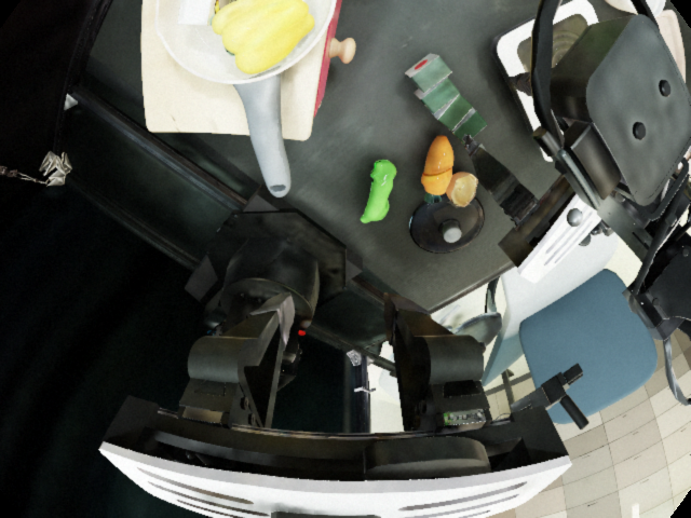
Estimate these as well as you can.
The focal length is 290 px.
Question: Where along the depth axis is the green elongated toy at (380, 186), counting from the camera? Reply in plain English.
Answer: Somewhere near 32.4 cm.

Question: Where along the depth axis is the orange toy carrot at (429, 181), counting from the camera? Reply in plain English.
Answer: Somewhere near 31.6 cm.

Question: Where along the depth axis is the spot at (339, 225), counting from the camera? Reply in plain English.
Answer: Somewhere near 40.3 cm.

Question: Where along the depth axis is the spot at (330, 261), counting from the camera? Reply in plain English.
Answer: Somewhere near 39.3 cm.

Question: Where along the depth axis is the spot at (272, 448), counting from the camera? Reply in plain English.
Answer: Somewhere near 6.7 cm.

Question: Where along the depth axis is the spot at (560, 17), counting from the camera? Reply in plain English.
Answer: Somewhere near 15.8 cm.

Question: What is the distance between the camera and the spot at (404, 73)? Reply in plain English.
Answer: The camera is 25.7 cm from the spot at (404, 73).

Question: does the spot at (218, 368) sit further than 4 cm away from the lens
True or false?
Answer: True

